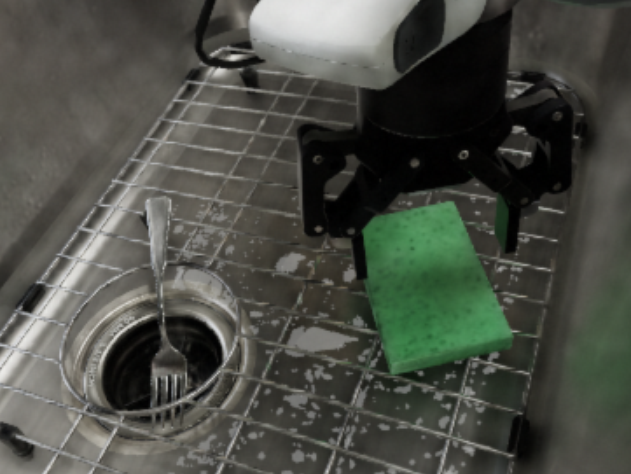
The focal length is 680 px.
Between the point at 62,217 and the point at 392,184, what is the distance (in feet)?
0.957

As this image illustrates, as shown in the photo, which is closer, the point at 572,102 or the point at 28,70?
the point at 28,70

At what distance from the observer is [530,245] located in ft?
1.623

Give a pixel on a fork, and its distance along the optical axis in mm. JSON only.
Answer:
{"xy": [165, 359], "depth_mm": 474}

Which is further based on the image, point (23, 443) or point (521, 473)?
point (23, 443)

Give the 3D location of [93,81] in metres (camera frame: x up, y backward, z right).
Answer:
(0.123, -0.537, -0.176)

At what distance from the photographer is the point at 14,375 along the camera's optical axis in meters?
0.470

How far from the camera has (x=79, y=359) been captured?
1.601 ft

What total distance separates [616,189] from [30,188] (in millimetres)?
391

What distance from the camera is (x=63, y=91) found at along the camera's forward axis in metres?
0.510

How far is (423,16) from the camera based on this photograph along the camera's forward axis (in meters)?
0.252

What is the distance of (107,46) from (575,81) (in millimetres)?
385

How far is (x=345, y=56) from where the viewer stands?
24.4 cm

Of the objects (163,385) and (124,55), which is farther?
(124,55)

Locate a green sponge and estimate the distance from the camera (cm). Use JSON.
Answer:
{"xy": [408, 249], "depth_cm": 45.6}

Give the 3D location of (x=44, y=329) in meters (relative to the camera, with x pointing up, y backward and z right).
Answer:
(-0.068, -0.493, -0.199)

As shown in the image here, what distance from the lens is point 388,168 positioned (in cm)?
36.0

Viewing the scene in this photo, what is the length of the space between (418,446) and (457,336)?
2.81 inches

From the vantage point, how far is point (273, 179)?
58.0 centimetres
